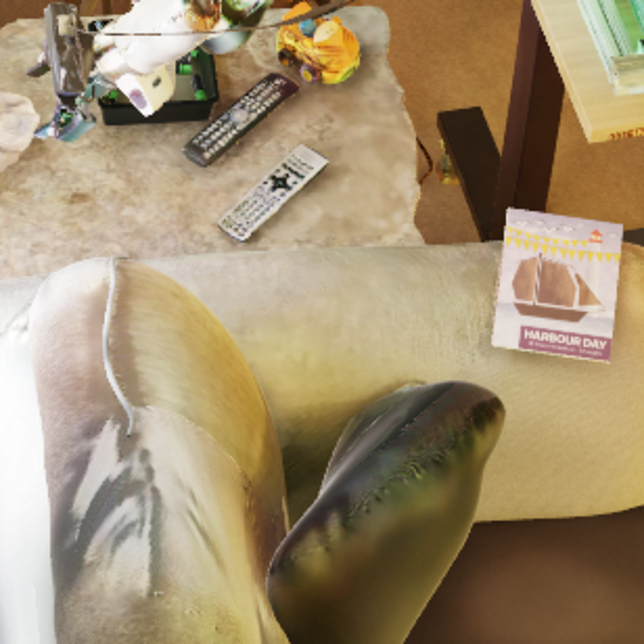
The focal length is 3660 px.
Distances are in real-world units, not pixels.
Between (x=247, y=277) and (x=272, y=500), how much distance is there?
334mm

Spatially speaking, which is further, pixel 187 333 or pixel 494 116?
pixel 494 116

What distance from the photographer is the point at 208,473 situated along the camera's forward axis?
14.490ft

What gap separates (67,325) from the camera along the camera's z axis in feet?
14.801

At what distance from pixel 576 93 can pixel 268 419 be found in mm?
687

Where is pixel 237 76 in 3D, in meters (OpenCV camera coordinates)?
(-0.120, -0.348, 5.184)

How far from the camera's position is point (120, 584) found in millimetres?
4242

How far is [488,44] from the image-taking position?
6.064 meters

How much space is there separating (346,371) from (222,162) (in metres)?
0.486

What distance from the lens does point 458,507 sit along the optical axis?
4.579 meters

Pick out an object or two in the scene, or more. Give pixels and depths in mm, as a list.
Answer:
- silver remote (287,187): 5026 mm
- dark green pillow (350,571): 4406 mm
- harbour day booklet (550,258): 4801 mm

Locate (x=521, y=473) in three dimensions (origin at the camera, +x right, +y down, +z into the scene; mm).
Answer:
(262, 199, 4804)

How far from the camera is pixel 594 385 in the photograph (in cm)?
476.3

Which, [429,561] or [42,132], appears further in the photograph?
[42,132]

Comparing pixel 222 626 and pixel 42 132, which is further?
pixel 42 132

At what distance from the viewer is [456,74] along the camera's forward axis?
6.016 metres

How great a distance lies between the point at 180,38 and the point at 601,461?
781 mm

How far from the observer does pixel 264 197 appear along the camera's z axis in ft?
16.452
